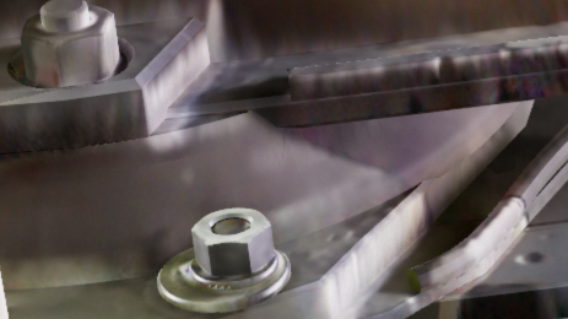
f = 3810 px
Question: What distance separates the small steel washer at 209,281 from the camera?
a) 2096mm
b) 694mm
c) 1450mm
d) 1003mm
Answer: d) 1003mm

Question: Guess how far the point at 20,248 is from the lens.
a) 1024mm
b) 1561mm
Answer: a) 1024mm

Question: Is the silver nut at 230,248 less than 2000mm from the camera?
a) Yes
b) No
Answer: a) Yes

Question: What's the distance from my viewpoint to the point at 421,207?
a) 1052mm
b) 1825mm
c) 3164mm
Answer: a) 1052mm

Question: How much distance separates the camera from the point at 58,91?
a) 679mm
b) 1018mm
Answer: b) 1018mm

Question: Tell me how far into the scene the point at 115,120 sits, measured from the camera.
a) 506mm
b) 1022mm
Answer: b) 1022mm

